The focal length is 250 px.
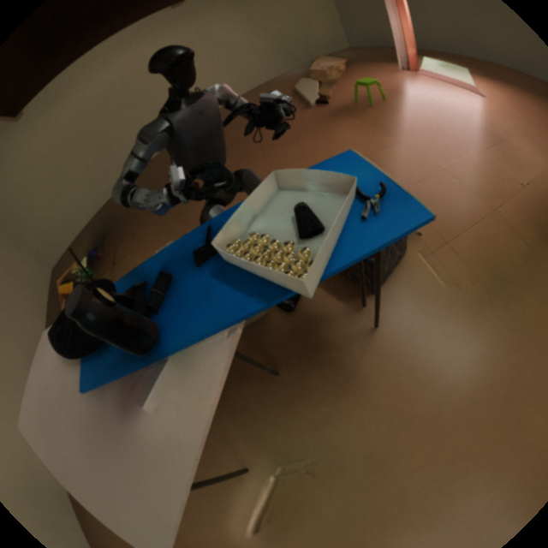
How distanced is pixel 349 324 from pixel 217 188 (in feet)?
3.05

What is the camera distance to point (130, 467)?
42.5 cm

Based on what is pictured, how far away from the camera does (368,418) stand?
90.0 cm

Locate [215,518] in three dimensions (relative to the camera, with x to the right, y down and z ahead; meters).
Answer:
(-0.309, 1.286, 0.805)

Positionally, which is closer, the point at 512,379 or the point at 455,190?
the point at 512,379

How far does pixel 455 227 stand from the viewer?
119.2 centimetres

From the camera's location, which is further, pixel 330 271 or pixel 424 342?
pixel 424 342

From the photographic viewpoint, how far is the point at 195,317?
58.5 cm

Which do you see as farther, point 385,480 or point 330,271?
point 385,480

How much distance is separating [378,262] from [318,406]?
747mm

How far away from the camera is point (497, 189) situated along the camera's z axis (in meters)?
1.17

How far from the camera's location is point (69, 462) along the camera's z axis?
1.559 ft

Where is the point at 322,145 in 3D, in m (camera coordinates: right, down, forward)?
(0.462, -1.223, 2.098)

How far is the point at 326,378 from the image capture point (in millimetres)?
1072

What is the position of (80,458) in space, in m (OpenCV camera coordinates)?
(-0.656, 0.627, 0.475)

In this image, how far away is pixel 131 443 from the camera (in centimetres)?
46.5

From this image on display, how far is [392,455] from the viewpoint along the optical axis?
76.5cm

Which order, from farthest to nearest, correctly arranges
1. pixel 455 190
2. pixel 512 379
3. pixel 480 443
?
pixel 455 190 → pixel 512 379 → pixel 480 443

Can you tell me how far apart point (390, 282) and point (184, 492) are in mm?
1248

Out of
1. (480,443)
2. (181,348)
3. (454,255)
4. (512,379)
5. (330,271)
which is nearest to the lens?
(330,271)

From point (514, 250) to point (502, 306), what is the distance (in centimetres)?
40.5

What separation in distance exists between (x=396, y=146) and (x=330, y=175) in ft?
5.55

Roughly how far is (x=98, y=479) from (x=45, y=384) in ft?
2.19
